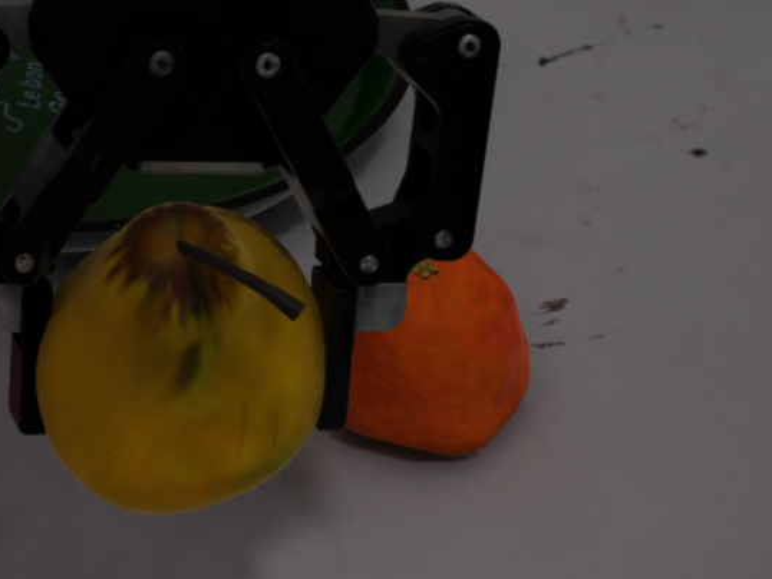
true width of the yellow pear at (181, 363): 0.074 m
